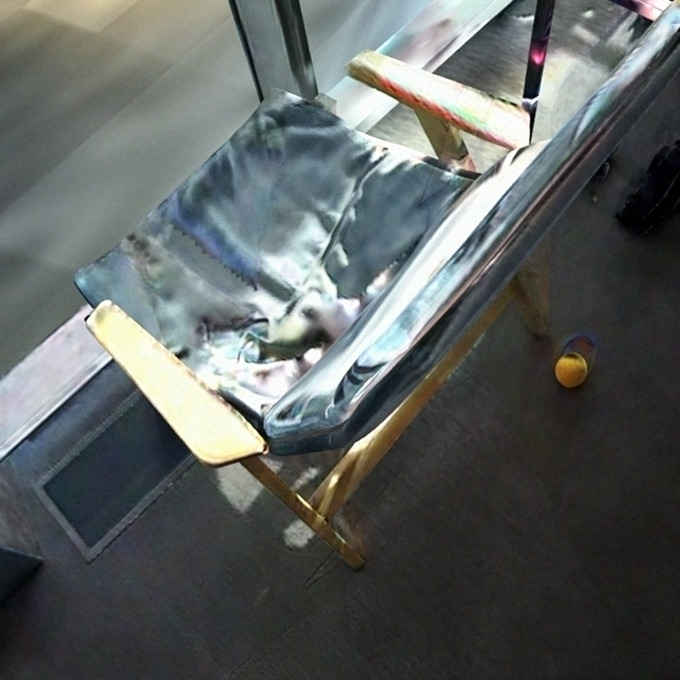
Input: Tell me the distance from the camera to the lounge chair @ (337,224). I need it in feet.
Output: 4.2 ft
Input: Report the depth difference of the spot at pixel (463,169) with respect to the spot at pixel (122,336). I need it in feet.
Output: 0.6 ft
Input: Any idea how far the lounge chair @ (337,224) is from the golden-yellow ball @ (575,368)? I need it in feet.
Output: 2.0 ft
Input: Is the spot at pixel (115,258) further away from the camera than the spot at pixel (607,168)?
Output: no
Input: What's the camera depth reading for the golden-yellow ball @ (575,368)? I need it in feet.
Output: 4.8 ft
